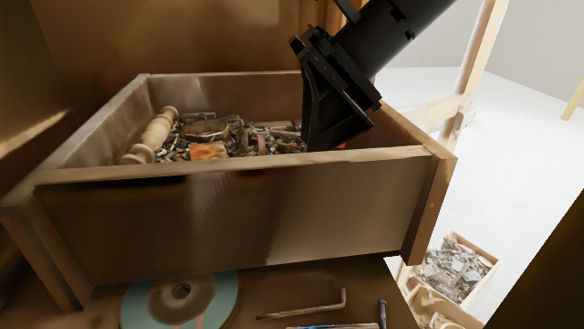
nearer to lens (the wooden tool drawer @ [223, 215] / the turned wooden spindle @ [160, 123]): The wooden tool drawer.
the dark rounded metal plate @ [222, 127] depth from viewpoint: 0.416 m.
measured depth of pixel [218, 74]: 0.451 m.
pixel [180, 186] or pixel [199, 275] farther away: Pixel [199, 275].
